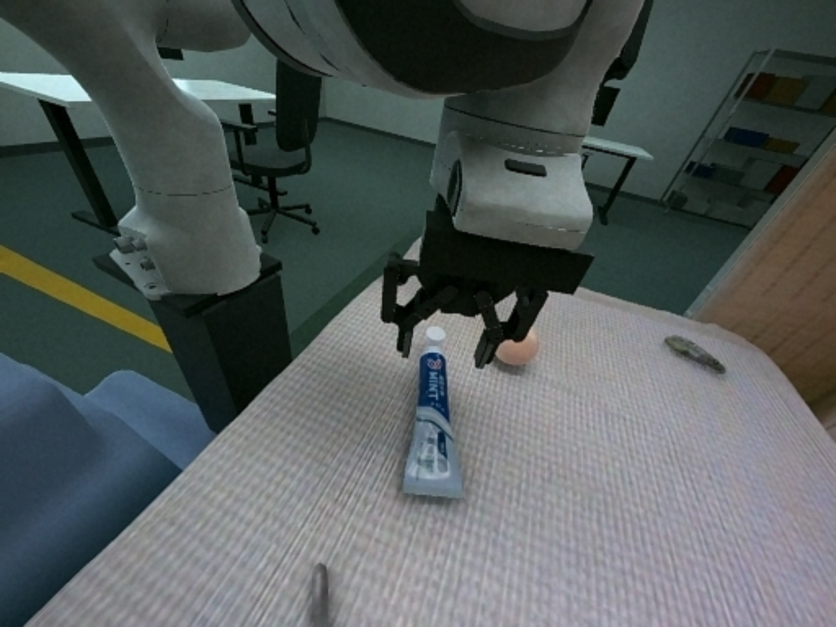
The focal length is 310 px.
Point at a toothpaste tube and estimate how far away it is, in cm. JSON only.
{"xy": [435, 467], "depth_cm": 29.7}
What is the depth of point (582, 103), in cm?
16.0
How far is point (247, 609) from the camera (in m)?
0.220
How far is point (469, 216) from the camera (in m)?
0.144
